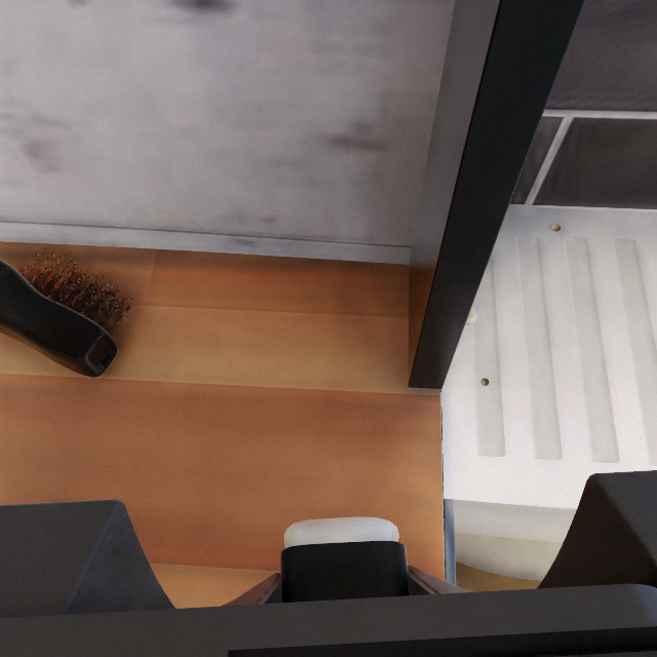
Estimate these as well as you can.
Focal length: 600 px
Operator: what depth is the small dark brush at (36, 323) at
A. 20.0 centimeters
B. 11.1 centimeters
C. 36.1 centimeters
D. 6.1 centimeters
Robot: A.
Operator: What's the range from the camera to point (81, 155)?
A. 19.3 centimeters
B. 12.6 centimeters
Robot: A.
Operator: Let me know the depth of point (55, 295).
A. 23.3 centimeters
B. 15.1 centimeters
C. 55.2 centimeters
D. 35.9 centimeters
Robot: A.
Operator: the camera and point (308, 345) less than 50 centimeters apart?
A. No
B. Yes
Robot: B.
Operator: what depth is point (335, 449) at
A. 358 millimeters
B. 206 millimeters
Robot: B.
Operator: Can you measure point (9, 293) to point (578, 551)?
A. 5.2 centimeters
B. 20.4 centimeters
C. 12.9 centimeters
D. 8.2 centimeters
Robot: B.
